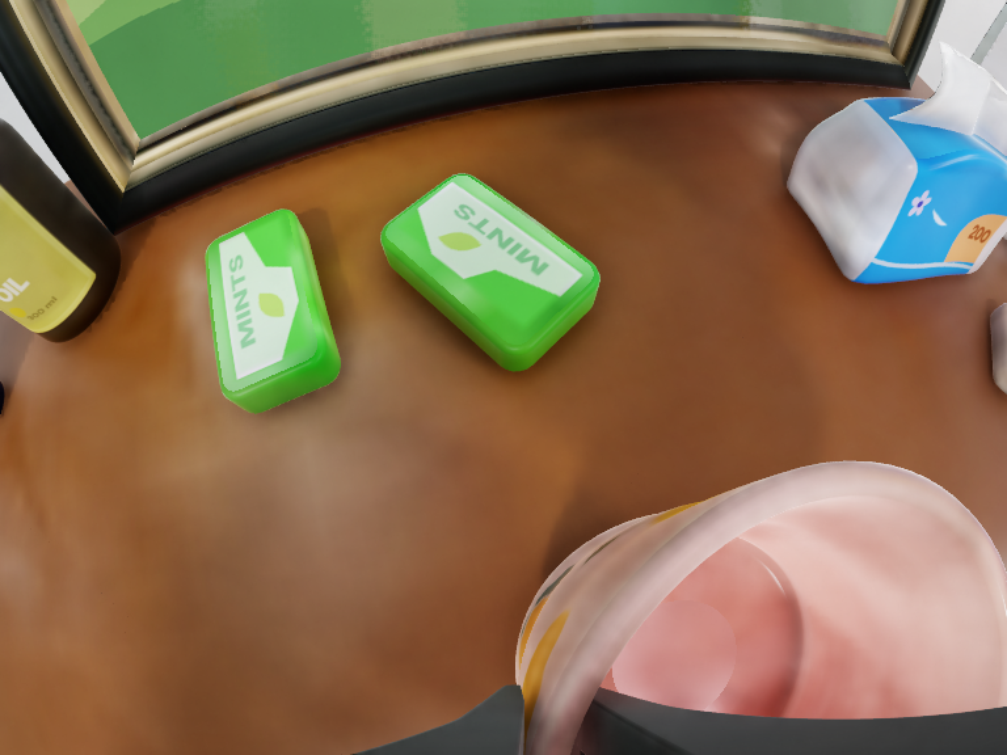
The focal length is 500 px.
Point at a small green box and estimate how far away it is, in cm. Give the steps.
Location: (453, 252)
Opposite edges: (444, 314), (532, 217)
Apparent size = sqrt((532 - 444)^2 + (314 - 217)^2) = 131 px
Actual size ≈ 5.4 cm
Depth = focal length * actual size / apparent size = 500 * 5.4 / 131 = 20.6 cm
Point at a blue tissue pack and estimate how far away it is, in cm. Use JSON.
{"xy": [877, 205], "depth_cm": 16.5}
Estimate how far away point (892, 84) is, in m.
0.27
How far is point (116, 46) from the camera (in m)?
0.15
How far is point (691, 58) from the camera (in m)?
0.24
